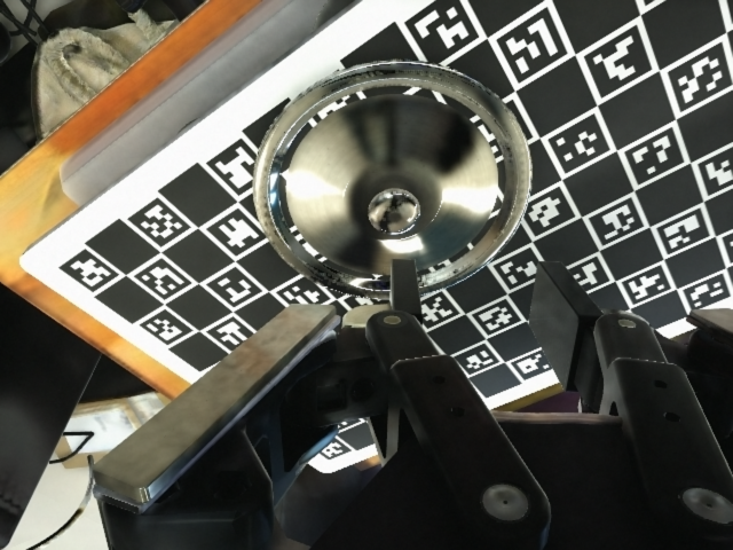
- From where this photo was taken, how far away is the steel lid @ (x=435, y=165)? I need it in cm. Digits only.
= 19.2
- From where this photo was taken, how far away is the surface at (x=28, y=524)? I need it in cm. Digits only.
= 156.7
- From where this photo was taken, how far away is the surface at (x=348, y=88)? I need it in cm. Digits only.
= 17.4
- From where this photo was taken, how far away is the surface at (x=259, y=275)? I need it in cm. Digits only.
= 22.6
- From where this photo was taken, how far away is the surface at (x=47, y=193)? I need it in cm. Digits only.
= 25.3
